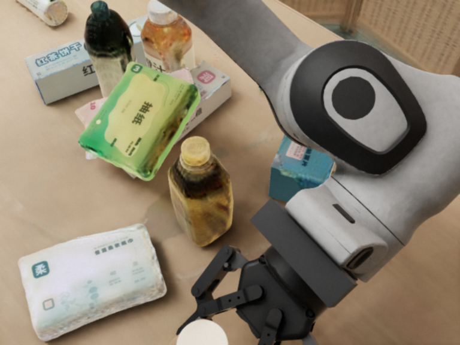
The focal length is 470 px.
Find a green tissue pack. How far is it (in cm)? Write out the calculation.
Position in the image: (139, 150)
Edges: (112, 163), (168, 74)
Apparent size = √((168 - 112)² + (163 - 74)²) = 105 px
Real size ≈ 13.9 cm
Depth = focal length · real size / apparent size = 470 · 13.9 / 105 = 62.2 cm
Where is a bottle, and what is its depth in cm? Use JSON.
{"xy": [190, 188], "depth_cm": 50.5}
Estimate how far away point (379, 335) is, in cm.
54.5
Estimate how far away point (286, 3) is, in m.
1.865
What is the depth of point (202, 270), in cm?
59.3
